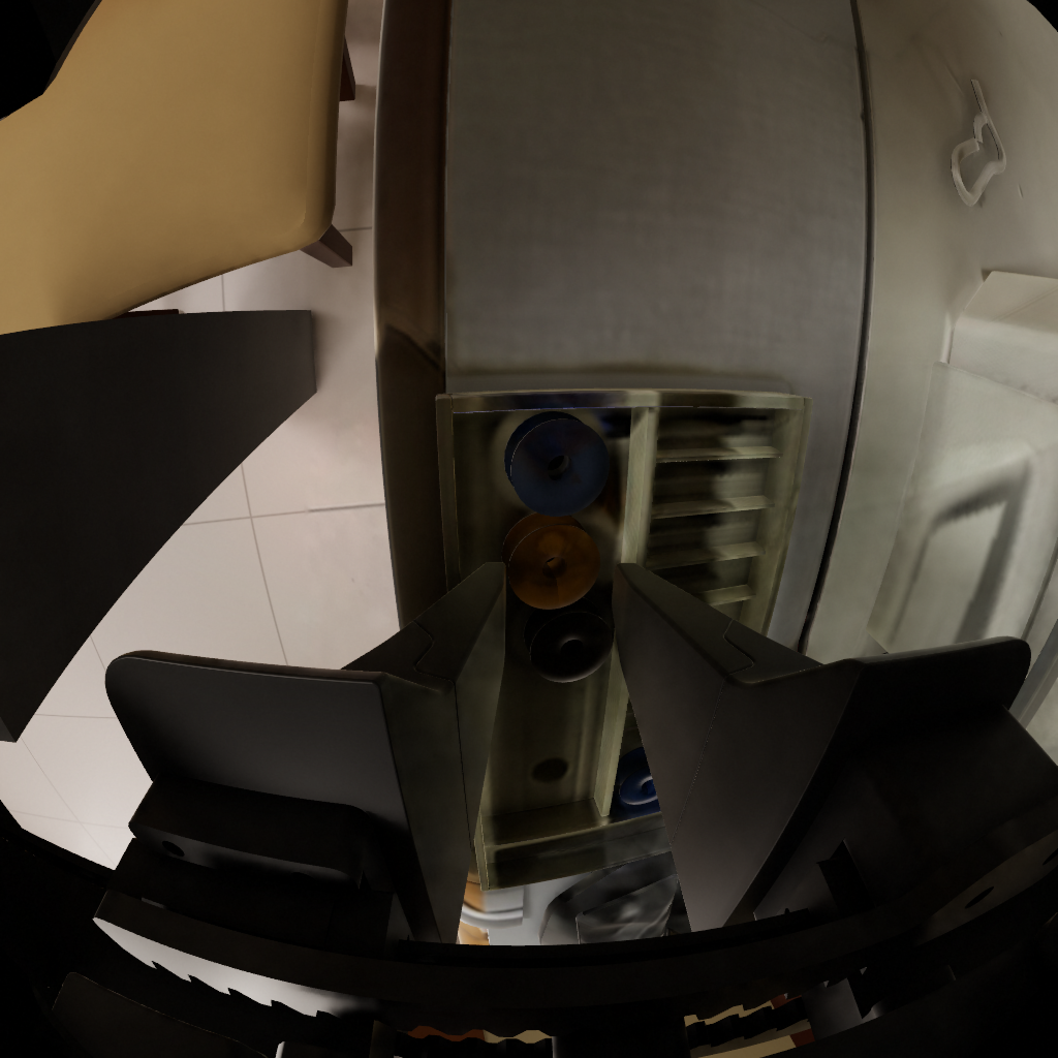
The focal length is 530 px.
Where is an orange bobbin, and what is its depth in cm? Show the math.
Location: (570, 569)
Edges: (528, 515), (572, 603)
Span in pixels = √((572 - 528)² + (603 - 515)²) = 98 px
True span ≈ 2.3 cm
Distance = focal length × true span / span in pixels = 530 × 2.3 / 98 = 12.4 cm
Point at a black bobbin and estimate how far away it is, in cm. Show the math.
Location: (580, 647)
Edges: (528, 650), (610, 631)
Span in pixels = √((610 - 528)² + (650 - 631)²) = 84 px
True span ≈ 2.1 cm
Distance = focal length × true span / span in pixels = 530 × 2.1 / 84 = 13.2 cm
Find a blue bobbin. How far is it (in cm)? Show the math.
Location: (520, 464)
Edges: (517, 425), (593, 501)
Span in pixels = √((593 - 517)² + (501 - 425)²) = 107 px
True span ≈ 2.3 cm
Distance = focal length × true span / span in pixels = 530 × 2.3 / 107 = 11.4 cm
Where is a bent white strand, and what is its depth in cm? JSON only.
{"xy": [960, 153], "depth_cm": 9.9}
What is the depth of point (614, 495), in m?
0.123
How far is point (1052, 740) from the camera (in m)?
0.090
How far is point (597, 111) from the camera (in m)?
0.089
